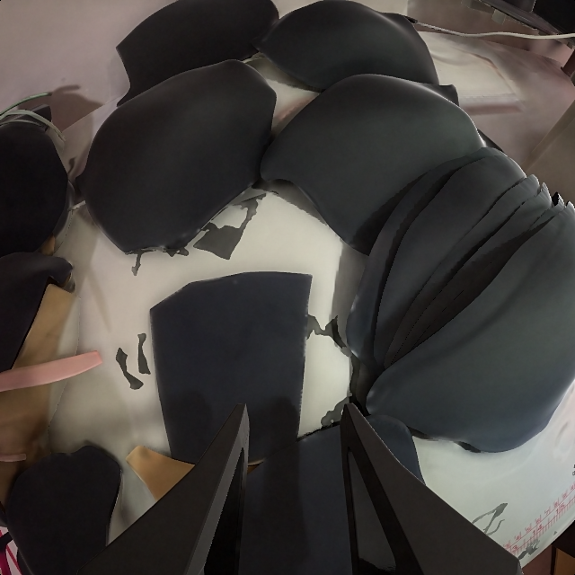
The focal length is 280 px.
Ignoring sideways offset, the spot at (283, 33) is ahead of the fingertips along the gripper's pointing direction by 18.4 cm.
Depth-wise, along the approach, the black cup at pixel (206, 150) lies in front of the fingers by 9.1 cm.
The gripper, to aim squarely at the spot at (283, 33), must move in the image up.
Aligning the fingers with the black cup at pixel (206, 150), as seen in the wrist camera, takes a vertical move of 8.5 cm up.
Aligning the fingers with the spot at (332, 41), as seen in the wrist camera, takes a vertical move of 17.6 cm up.
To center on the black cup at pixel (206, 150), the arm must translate left.
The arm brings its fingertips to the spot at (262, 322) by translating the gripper 1.5 cm left, 0.6 cm up and 4.8 cm forward.
